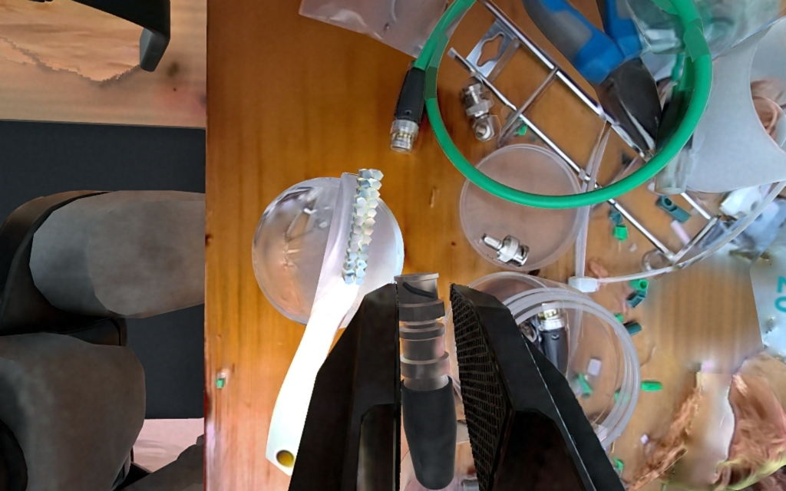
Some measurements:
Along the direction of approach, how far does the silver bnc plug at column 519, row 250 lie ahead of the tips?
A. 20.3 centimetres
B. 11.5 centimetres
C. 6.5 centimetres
C. 6.5 centimetres
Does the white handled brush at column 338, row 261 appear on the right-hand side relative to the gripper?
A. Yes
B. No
B. No
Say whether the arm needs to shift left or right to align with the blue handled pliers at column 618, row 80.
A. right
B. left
A. right
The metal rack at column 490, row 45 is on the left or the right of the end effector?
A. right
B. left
A. right
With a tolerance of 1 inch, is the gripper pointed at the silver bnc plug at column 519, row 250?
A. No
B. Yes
A. No
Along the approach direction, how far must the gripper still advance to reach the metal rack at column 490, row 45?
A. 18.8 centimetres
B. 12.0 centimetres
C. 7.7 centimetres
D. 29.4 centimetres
B. 12.0 centimetres
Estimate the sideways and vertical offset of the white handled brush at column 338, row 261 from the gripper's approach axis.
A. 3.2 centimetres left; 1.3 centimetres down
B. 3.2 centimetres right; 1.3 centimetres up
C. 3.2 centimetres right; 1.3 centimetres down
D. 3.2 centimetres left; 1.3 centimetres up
A. 3.2 centimetres left; 1.3 centimetres down
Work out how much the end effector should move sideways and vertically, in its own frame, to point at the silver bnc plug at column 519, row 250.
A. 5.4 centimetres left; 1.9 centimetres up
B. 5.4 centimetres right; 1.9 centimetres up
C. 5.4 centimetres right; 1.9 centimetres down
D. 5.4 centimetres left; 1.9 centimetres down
C. 5.4 centimetres right; 1.9 centimetres down
